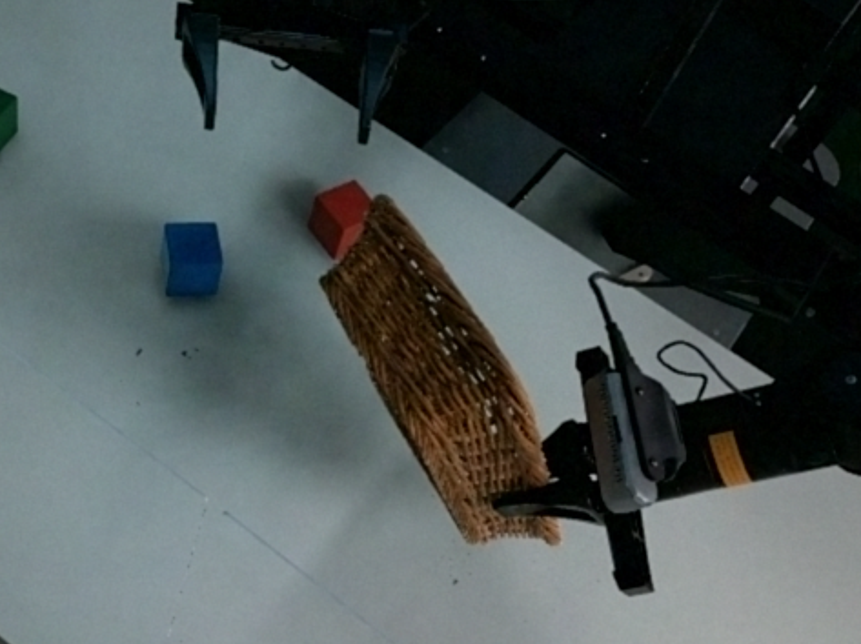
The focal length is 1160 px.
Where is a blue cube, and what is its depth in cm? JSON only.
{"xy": [181, 264], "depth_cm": 104.7}
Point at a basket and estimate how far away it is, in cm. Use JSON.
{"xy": [388, 271], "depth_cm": 73.9}
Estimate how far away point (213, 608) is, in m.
0.920
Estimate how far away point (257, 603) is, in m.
0.930
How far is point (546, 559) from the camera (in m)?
1.001
